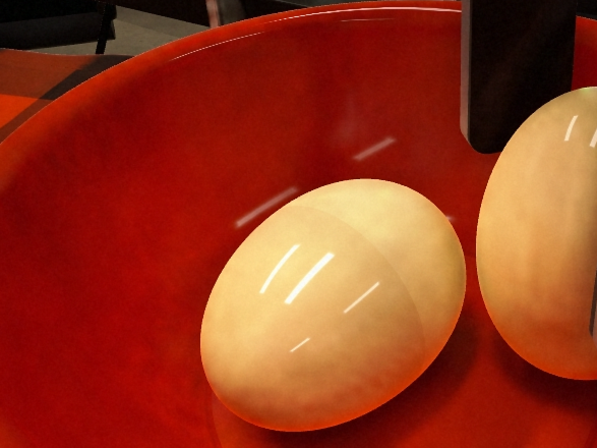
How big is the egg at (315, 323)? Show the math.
Actual span ≈ 5.6 cm
Endpoints: (229, 410), (435, 204)
Span in pixels = √((435 - 229)² + (410 - 204)²) = 291 px
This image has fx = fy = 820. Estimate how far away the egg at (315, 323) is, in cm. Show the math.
Distance from the camera = focal length × actual span / span in pixels = 820 × 5.6 / 291 = 15.8 cm
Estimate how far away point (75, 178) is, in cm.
17.6
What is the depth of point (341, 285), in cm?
14.6
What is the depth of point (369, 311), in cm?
14.6
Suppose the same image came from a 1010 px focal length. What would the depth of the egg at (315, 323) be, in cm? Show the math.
Distance from the camera = focal length × actual span / span in pixels = 1010 × 5.6 / 291 = 19.4 cm
